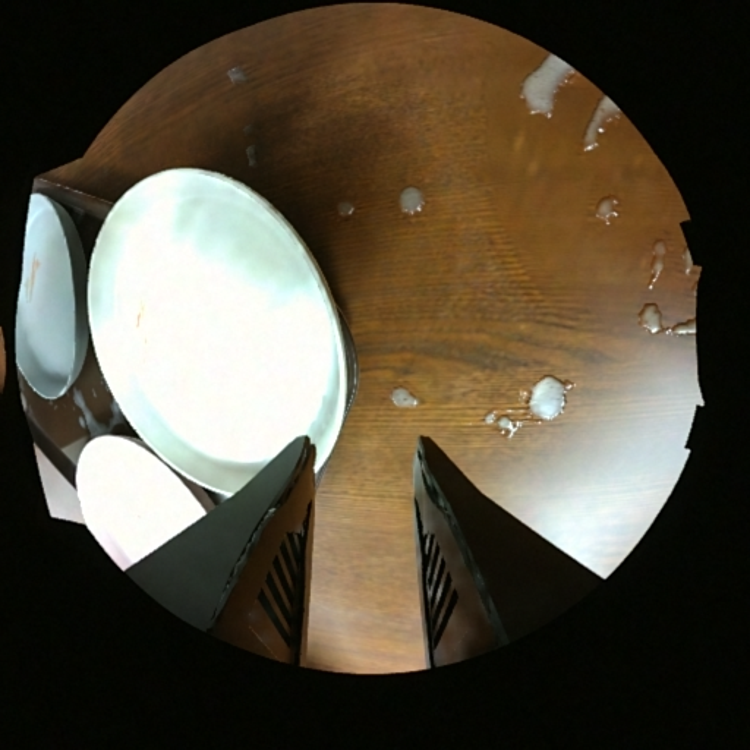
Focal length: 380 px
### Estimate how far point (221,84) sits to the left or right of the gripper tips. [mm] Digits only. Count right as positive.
-86

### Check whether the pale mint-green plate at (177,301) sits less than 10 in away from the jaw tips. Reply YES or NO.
YES

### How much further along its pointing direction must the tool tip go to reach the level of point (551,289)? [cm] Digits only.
7.3

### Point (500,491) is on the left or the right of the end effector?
right

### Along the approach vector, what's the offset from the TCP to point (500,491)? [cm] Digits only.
4.9

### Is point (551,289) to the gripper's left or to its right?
right

